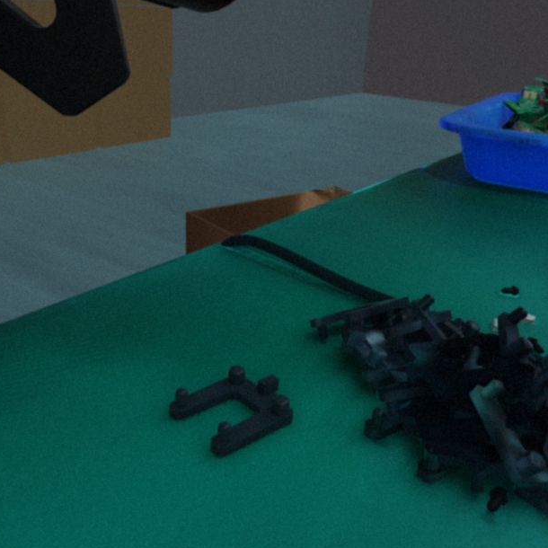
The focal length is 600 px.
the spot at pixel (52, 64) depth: 10.8 centimeters
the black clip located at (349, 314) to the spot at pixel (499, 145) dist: 24.4 centimeters
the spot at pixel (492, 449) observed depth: 12.9 centimeters
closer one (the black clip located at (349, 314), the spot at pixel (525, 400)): the spot at pixel (525, 400)
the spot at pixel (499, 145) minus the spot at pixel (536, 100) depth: -15.9 centimeters
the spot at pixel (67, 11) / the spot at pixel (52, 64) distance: 0.9 centimeters
